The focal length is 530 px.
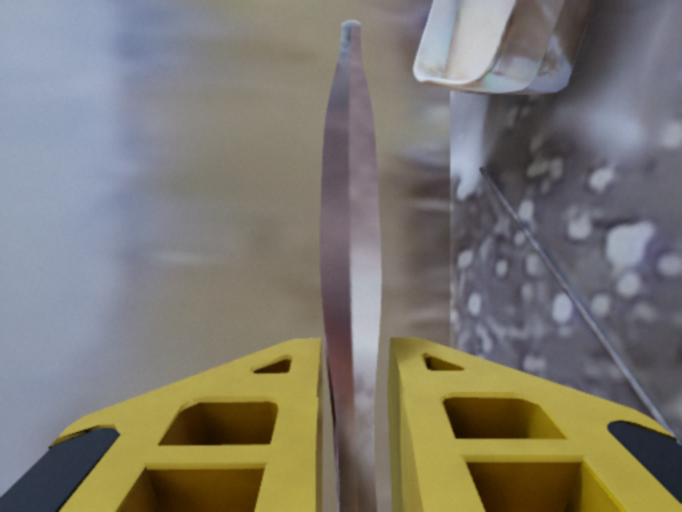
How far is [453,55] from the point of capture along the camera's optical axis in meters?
0.444

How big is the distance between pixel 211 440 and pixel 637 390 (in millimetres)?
292

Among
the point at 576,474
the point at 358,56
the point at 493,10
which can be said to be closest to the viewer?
the point at 576,474

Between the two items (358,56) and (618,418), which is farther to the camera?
(358,56)

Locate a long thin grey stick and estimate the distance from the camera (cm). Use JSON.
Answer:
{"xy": [594, 327], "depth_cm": 32.3}

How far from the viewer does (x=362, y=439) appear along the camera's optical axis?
60 mm

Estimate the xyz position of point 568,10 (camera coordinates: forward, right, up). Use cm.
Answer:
(35.5, 15.2, 16.4)

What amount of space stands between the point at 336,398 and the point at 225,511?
0.018 metres

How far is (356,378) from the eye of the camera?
0.065 meters

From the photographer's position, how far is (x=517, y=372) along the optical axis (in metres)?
0.066

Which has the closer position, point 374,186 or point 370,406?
point 370,406

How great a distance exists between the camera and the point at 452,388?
2.43 inches

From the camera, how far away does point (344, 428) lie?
61 mm

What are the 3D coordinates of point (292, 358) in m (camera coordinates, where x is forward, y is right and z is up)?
(0.071, -0.006, -0.014)

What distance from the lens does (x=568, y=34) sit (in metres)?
0.362

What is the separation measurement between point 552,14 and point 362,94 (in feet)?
1.031

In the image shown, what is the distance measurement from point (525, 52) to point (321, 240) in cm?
32.9

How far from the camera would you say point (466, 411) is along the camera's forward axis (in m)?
0.062
